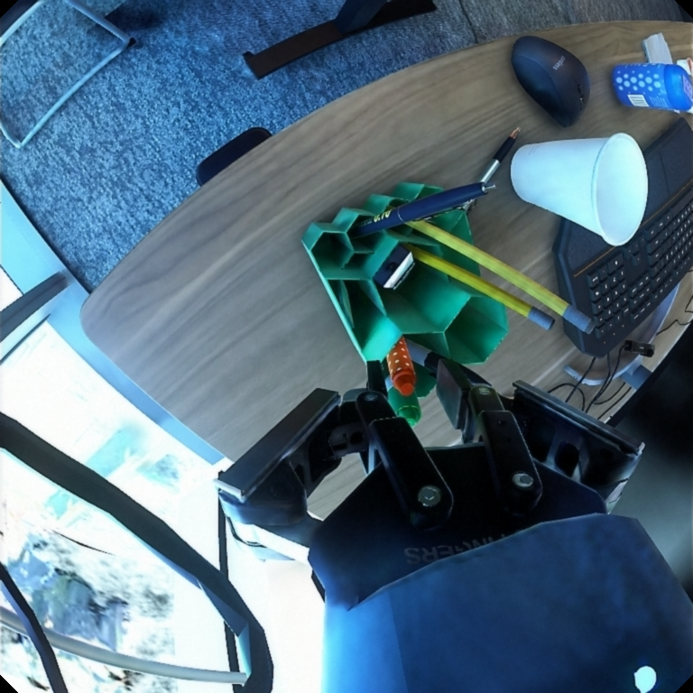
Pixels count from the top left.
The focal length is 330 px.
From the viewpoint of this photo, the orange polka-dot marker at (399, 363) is 18.5 cm away.
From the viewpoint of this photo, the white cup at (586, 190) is 16.7 cm away.
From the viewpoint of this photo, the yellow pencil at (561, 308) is 14.5 cm away.
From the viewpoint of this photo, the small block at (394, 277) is 19.1 cm away.
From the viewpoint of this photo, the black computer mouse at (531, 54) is 17.1 cm away.
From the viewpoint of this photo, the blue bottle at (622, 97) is 21.1 cm away.
